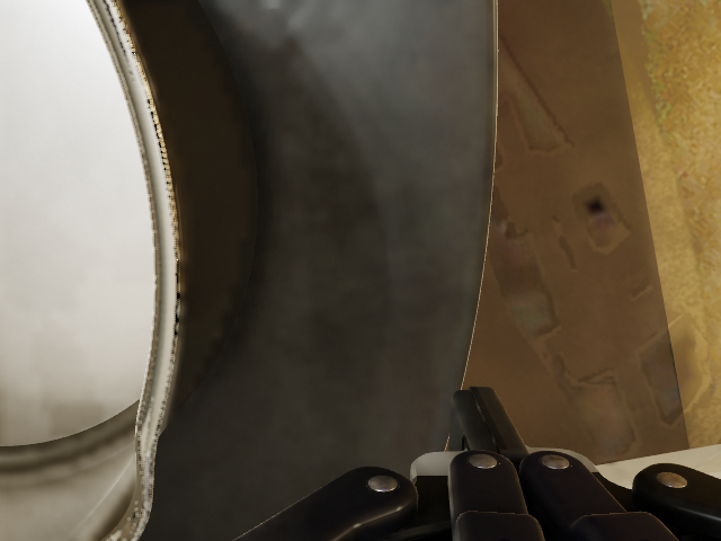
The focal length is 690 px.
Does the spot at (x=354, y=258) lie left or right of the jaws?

left

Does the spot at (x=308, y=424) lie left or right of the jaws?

left

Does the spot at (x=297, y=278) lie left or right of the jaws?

left

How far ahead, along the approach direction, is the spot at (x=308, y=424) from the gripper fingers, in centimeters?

9.4 centimeters

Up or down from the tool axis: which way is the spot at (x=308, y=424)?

down

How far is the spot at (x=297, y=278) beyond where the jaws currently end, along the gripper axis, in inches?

3.7 inches

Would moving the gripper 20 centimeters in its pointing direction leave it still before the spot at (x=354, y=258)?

no

